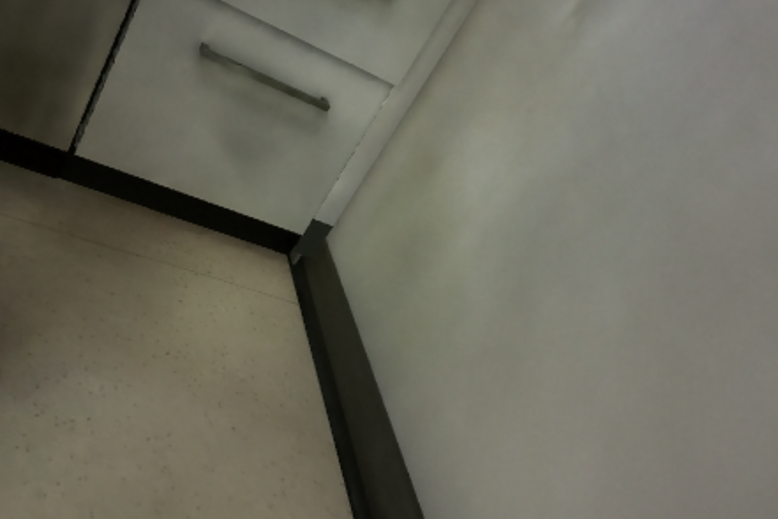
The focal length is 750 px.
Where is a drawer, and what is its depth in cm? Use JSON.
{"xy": [219, 119], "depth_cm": 129.4}
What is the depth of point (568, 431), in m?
0.80
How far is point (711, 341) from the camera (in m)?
0.69
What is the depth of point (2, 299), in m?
1.06
